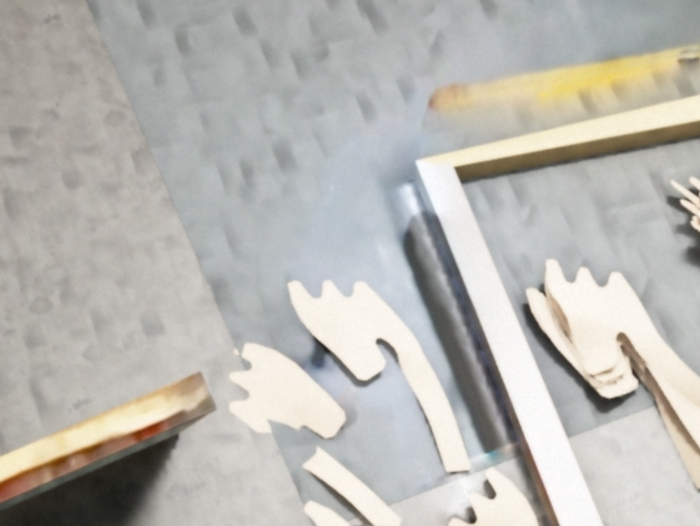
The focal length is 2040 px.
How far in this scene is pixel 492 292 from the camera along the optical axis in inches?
72.04

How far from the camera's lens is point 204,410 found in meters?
1.387

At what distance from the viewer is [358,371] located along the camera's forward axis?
1.809 metres

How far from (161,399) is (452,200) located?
561 millimetres

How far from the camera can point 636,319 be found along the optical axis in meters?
1.818

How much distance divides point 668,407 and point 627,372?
0.156 feet

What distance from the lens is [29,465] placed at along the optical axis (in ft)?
4.466

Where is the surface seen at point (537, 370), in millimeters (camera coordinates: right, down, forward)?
(165, 94, 1792)

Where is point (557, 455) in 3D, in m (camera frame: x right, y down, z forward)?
(0.178, 0.166, 1.753)

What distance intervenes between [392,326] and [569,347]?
160 mm

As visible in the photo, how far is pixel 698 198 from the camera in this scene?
1906 mm

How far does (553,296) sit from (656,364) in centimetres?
11.0

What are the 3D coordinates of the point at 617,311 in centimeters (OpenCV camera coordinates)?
(23.9, 4.4, 182.4)

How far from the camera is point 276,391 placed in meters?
1.804

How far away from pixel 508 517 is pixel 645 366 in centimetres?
19.2

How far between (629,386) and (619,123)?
26.7cm

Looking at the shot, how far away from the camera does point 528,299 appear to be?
6.030ft

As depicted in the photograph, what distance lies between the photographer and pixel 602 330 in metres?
1.819
